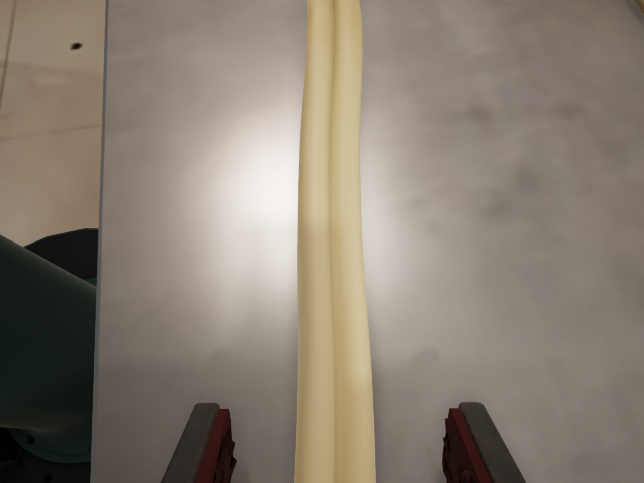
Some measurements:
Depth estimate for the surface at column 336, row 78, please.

Approximately 0.151 m.

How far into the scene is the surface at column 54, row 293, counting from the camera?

Approximately 0.389 m.

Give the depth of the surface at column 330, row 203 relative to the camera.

Approximately 0.131 m.

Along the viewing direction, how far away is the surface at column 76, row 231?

Approximately 0.684 m.

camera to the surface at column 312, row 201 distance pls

Approximately 0.130 m.

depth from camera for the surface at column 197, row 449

Approximately 0.081 m.

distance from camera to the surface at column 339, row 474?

Approximately 0.100 m.

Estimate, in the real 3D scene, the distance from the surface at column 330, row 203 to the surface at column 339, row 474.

Approximately 0.073 m.

